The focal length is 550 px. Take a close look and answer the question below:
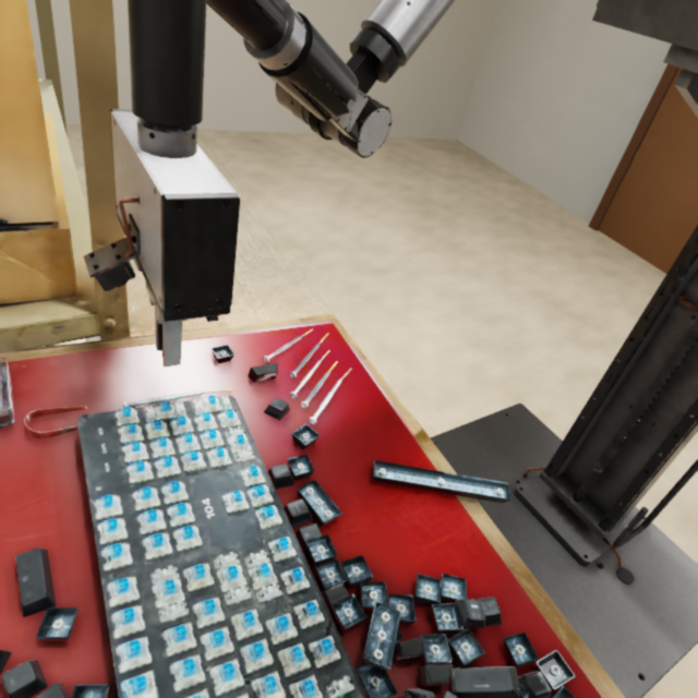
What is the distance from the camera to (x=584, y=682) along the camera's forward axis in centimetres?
36.0

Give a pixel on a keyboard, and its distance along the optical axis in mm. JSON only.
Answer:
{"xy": [229, 544], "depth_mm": 371}

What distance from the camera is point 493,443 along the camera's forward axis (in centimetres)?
108.9

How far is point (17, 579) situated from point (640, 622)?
34.18 inches

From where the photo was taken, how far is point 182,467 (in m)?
0.412

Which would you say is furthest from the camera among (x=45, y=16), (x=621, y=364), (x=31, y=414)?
(x=45, y=16)

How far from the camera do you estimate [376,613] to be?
35.7 cm

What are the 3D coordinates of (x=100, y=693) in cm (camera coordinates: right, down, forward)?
(-13.7, 19.0, 30.1)

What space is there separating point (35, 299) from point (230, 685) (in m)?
0.507

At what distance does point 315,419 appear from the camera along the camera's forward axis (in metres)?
0.495

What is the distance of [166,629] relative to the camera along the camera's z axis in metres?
0.317

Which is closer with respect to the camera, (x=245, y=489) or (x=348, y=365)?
(x=245, y=489)

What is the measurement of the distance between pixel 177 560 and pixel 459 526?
8.58 inches

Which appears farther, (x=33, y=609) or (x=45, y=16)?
(x=45, y=16)

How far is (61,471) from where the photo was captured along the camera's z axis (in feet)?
1.348

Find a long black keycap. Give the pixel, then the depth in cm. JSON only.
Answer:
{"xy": [41, 578], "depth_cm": 33.9}

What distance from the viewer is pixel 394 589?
0.387 m

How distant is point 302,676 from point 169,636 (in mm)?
80

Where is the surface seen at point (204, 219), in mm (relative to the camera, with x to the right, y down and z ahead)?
(-83, -74, 315)
